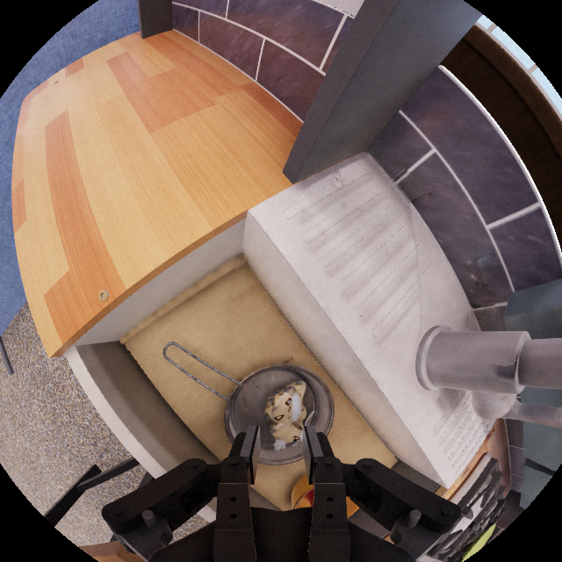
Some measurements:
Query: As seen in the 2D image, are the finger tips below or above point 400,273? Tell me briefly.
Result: In the 2D image, the finger tips are below point 400,273.
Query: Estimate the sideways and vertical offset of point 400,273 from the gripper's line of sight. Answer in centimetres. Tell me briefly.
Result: That's 8.1 centimeters to the right and 10.9 centimeters up.
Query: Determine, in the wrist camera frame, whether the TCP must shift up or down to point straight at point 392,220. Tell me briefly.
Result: Up from the camera's view.
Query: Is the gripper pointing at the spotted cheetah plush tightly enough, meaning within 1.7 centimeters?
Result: yes
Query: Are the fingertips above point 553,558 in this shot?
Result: Yes.
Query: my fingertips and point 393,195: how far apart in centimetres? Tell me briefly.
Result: I'd put it at 19.2 centimeters.
